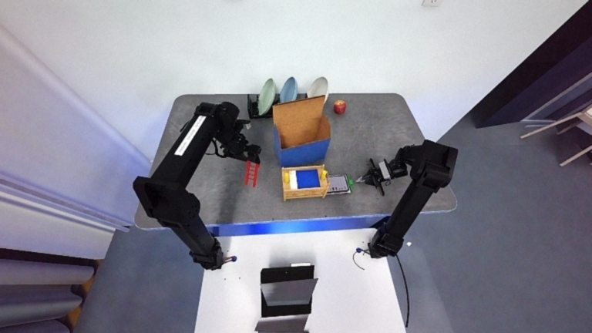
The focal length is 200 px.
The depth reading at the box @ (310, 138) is 99 centimetres.
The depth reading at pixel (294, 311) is 62 centimetres.
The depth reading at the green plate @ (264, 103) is 108 centimetres.
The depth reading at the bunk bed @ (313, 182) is 80 centimetres.
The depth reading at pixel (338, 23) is 89 centimetres.
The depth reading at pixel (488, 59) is 110 centimetres.
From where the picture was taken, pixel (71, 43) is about 88 centimetres away.
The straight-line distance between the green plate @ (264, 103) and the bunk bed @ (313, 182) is 56 centimetres.
